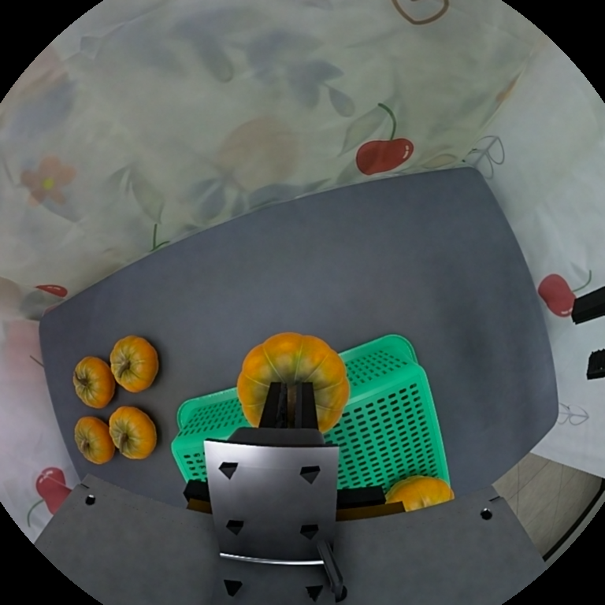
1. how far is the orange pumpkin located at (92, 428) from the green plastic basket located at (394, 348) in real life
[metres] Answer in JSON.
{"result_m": 0.465}
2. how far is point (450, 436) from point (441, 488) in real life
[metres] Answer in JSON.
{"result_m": 0.176}
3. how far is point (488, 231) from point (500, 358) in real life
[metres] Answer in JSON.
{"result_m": 0.230}
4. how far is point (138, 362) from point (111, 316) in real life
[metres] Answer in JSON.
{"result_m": 0.127}
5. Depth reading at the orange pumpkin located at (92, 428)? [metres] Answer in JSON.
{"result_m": 0.251}
